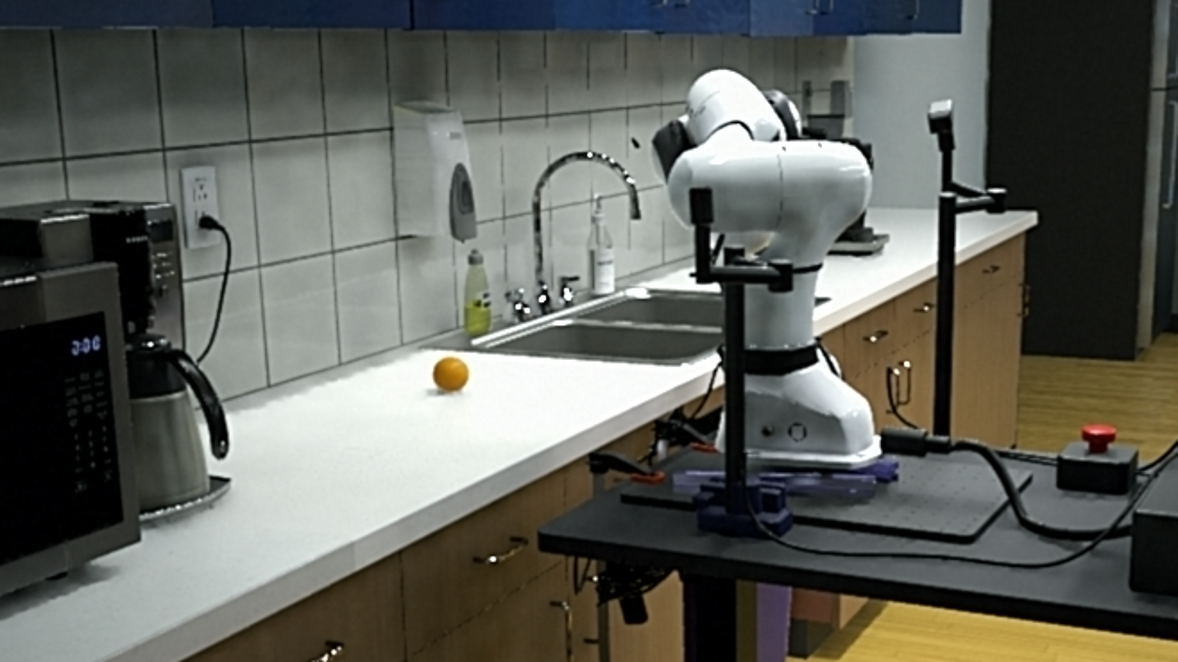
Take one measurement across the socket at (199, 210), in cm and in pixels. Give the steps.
Actual span ≈ 12.2 cm
Edge pixels: (196, 166), (202, 246)
Span in pixels = √((202 − 196)² + (246 − 166)²) = 80 px
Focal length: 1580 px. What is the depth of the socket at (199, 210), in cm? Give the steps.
Depth = focal length × actual span / span in pixels = 1580 × 12.2 / 80 = 240.9 cm
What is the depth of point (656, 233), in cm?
398.9
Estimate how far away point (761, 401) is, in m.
1.969
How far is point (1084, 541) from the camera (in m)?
1.783
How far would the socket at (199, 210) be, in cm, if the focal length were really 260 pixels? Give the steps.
Depth = focal length × actual span / span in pixels = 260 × 12.2 / 80 = 39.6 cm
